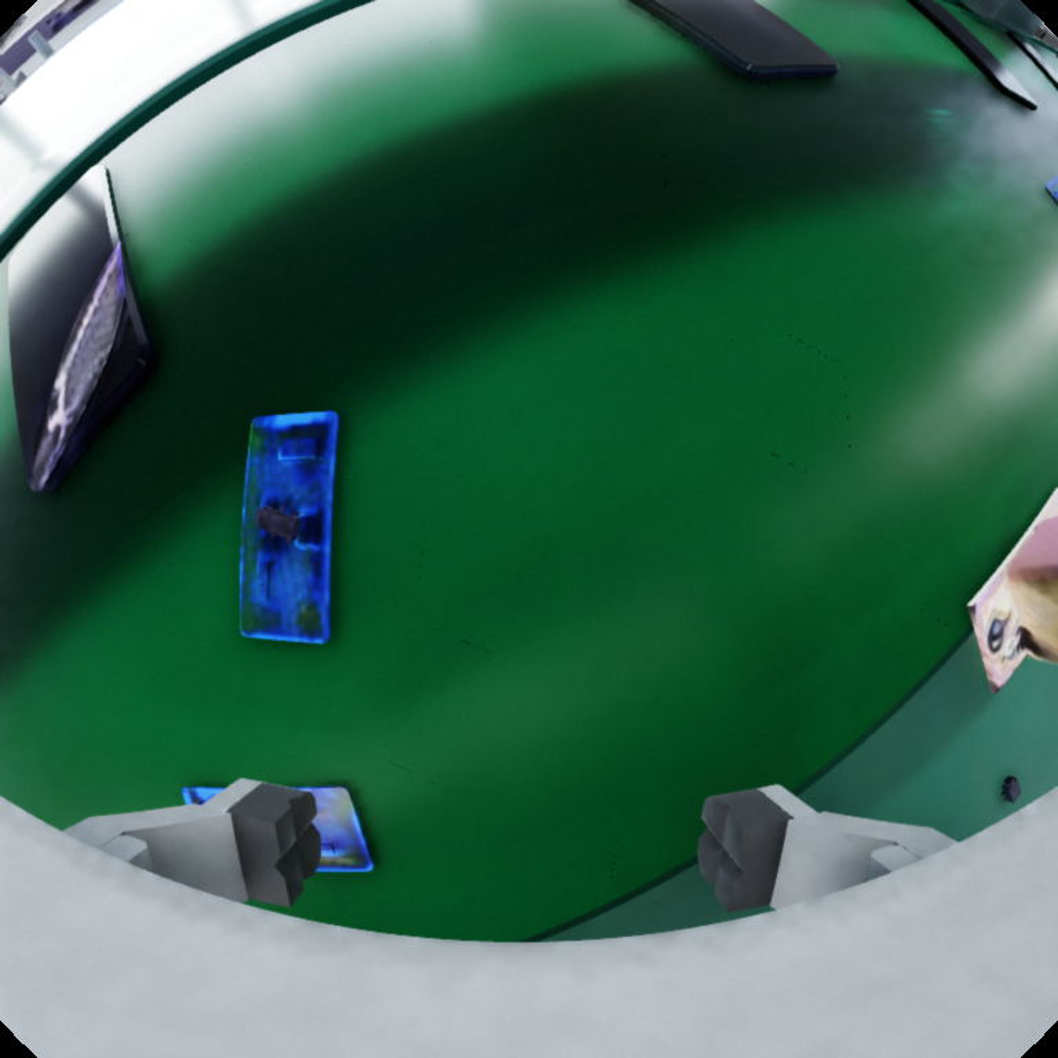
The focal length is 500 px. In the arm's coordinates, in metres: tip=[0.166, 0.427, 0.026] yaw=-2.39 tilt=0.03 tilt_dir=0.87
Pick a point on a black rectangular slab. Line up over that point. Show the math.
Black rectangular slab: at (766, 51)
Spot straight below the gripper: (516, 755)
Error right in the picture ≈ 0.116 m
Error up in the picture ≈ 0.293 m
Picture right, in the arm's axes = (cos(yaw), sin(yaw)) = (cos(-2.39), sin(-2.39)) = (-0.731, -0.683)
Picture up, in the arm's axes = (-sin(yaw), cos(yaw)) = (0.683, -0.731)
Move = error right × picture right + error up × picture up = 0.116 × (-0.731, -0.683) + 0.293 × (0.683, -0.731) = (0.115, -0.293) m
Goal = tip + move = (0.166, 0.427) + (0.115, -0.293) = (0.281, 0.134) m
Distance to move = √(0.115² + (-0.293)²) = 0.315 m
Lined up before moving (within 0.02 m)? 0.315 ≥ 0.02, so no
